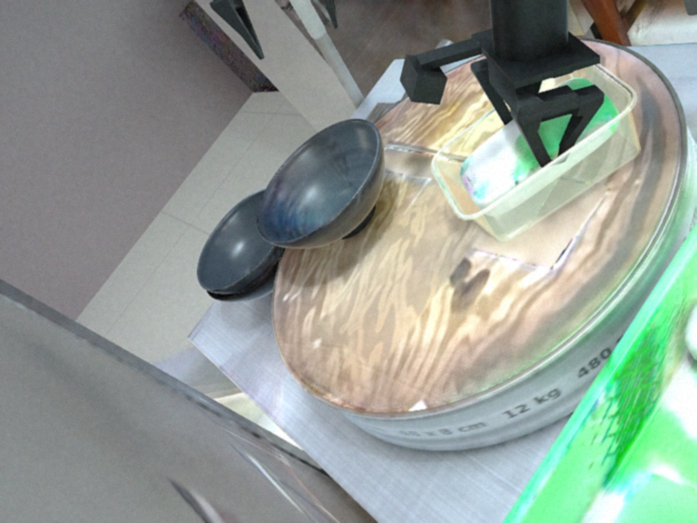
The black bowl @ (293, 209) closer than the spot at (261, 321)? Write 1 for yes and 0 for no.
1
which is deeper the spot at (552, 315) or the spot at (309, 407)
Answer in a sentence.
The spot at (309, 407) is more distant.
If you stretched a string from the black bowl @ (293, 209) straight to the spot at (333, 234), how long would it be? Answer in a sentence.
The distance is about 128 millimetres.
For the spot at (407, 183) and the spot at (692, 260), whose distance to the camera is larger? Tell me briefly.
The spot at (407, 183).
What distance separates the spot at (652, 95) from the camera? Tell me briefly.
Close to 540 millimetres.
